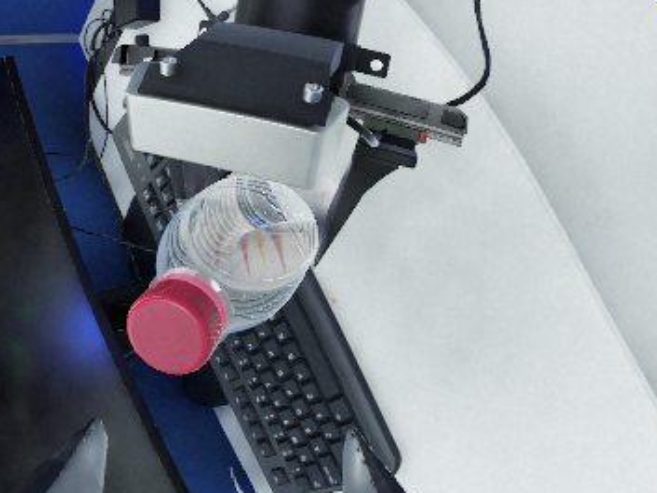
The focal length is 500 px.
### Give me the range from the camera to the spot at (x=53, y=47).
approx. 0.680m

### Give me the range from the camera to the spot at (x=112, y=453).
approx. 0.340m

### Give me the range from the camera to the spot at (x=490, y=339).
approx. 0.328m

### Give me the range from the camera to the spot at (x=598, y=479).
approx. 0.285m

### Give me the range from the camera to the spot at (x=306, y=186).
approx. 0.155m

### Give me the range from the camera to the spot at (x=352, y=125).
approx. 0.168m

